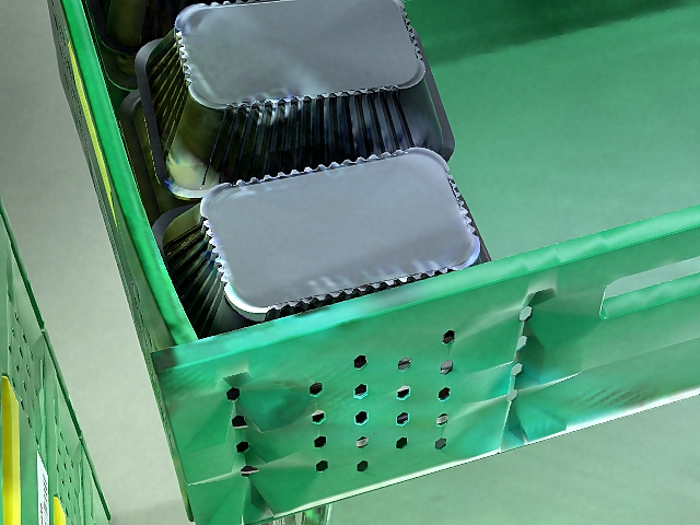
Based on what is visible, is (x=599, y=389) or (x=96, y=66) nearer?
(x=96, y=66)

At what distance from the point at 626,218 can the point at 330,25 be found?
0.27 meters

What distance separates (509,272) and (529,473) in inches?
17.90

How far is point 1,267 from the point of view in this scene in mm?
964

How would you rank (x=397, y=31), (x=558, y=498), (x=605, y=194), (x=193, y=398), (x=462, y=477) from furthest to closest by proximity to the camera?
(x=558, y=498) → (x=462, y=477) → (x=605, y=194) → (x=397, y=31) → (x=193, y=398)

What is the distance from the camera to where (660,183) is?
969mm

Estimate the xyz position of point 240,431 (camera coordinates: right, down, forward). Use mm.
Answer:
(-60, 92, 751)

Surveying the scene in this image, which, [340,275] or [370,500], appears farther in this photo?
[370,500]

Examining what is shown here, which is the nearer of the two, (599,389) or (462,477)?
(599,389)

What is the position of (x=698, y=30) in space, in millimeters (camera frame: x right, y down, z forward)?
(264, -176, 1050)

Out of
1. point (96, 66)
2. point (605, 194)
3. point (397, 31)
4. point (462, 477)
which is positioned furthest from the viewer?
point (462, 477)

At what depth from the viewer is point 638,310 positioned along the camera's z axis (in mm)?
755

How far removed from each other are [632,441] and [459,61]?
1.078 ft

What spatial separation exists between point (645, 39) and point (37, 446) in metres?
0.55

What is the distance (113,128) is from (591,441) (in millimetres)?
506

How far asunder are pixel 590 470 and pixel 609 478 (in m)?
0.03

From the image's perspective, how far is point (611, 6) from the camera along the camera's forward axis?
1.06 m

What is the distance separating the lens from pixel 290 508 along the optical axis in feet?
2.69

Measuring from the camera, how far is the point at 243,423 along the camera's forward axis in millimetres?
744

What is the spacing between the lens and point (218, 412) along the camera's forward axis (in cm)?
72.3

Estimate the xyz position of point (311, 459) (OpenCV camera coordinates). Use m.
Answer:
(-0.022, 0.111, 0.782)

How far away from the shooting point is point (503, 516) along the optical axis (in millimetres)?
1173

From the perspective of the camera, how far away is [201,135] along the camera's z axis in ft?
2.56
